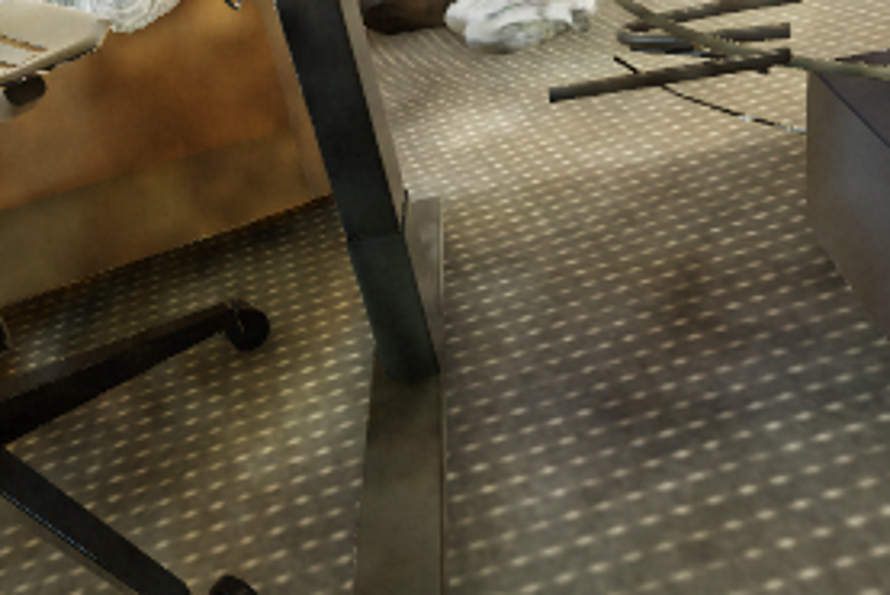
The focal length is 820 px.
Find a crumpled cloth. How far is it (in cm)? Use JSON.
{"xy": [538, 11], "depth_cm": 146.3}
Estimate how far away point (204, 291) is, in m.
1.041
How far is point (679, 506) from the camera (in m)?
0.614
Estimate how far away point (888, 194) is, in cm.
64.0
